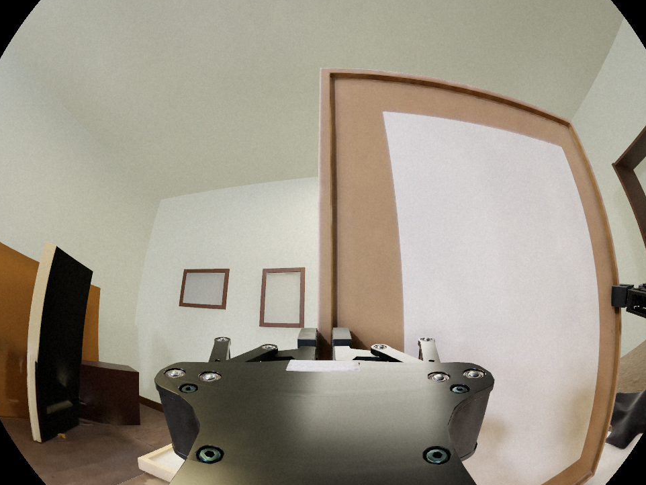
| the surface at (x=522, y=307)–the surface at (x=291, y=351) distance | 139 millimeters. |
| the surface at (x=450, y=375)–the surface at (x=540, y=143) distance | 222 millimeters. |
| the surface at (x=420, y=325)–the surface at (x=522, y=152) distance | 159 millimeters. |
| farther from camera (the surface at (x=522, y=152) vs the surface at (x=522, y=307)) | The surface at (x=522, y=152). |
